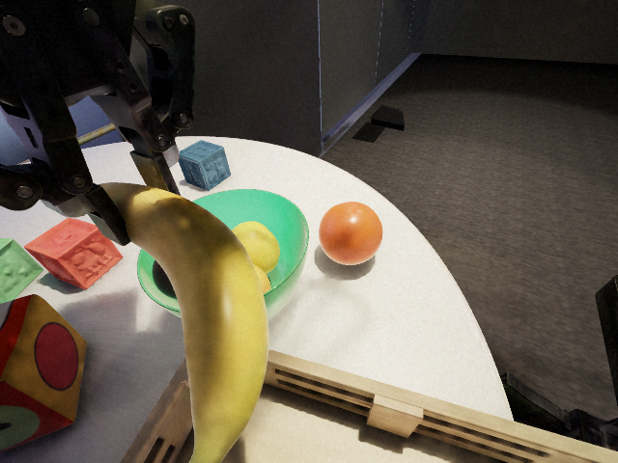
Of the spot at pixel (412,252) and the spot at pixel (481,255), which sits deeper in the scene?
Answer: The spot at pixel (481,255)
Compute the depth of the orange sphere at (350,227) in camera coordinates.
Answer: 28.9 centimetres
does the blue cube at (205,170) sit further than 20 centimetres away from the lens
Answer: Yes
